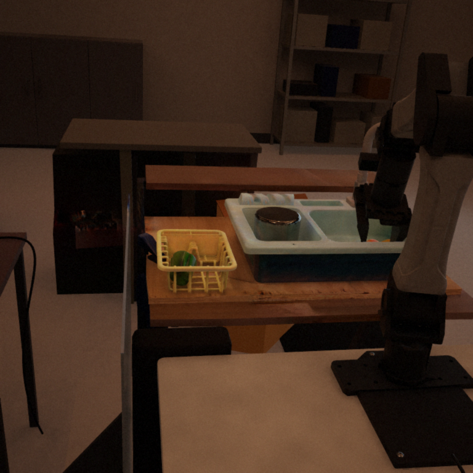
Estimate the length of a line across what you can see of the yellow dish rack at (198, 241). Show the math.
Real size ≈ 13.2 cm
Edges: (157, 261), (235, 261)
Apparent size = 235 − 157 = 78 px
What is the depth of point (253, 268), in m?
0.984
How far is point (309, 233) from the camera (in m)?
1.050
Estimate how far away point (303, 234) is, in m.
1.081
